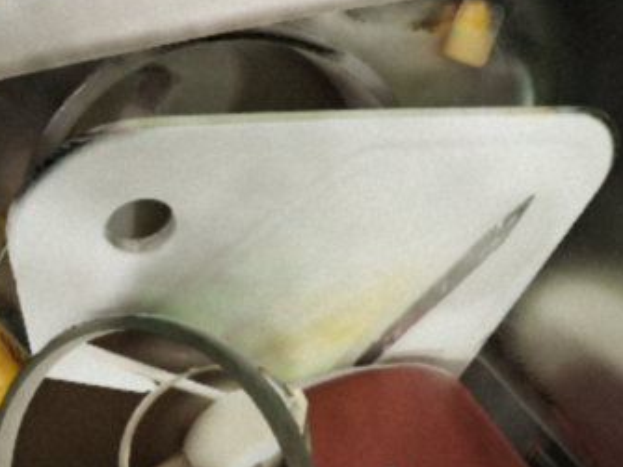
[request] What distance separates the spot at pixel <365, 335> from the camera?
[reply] The distance from the camera to the spot at pixel <365, 335> is 11 in.
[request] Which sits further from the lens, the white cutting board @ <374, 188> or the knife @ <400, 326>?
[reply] Given the knife @ <400, 326> and the white cutting board @ <374, 188>, the farther one from the lens is the knife.
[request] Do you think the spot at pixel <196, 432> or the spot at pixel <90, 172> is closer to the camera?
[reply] Weighing the spot at pixel <196, 432> against the spot at pixel <90, 172> for camera distance, the nearer is the spot at pixel <90, 172>.
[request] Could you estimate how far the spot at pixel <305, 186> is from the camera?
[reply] The depth of the spot at pixel <305, 186> is 7 in.
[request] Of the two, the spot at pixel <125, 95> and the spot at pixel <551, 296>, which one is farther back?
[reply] Of the spot at pixel <125, 95> and the spot at pixel <551, 296>, the more distant from the viewpoint is the spot at pixel <551, 296>.
